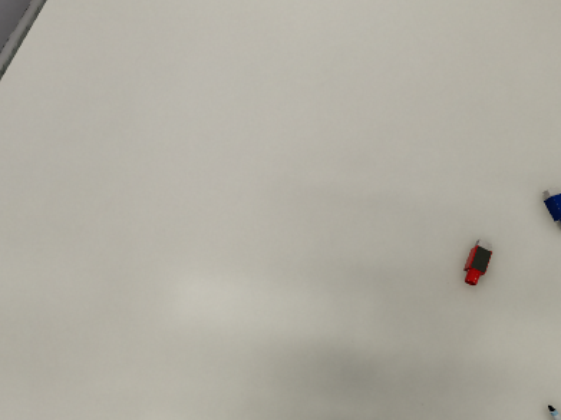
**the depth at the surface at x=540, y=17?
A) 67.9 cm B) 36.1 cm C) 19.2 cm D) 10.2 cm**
B)

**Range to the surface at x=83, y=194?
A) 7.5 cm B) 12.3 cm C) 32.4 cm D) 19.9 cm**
C)

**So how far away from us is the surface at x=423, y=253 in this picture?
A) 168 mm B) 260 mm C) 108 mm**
B)

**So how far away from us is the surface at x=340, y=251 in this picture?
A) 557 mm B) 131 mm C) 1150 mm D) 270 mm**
D)

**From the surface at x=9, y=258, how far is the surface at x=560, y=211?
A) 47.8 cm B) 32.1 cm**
A)

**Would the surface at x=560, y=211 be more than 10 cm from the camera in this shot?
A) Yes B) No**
A)

